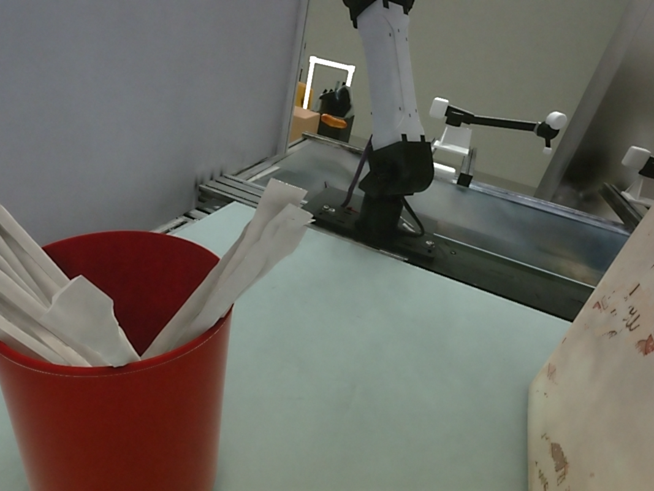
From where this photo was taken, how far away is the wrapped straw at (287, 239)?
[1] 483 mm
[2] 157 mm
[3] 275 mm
2
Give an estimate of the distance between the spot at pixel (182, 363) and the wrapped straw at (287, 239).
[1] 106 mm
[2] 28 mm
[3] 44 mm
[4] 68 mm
4
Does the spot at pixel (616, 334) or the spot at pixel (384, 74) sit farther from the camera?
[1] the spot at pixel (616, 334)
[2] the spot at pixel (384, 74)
2
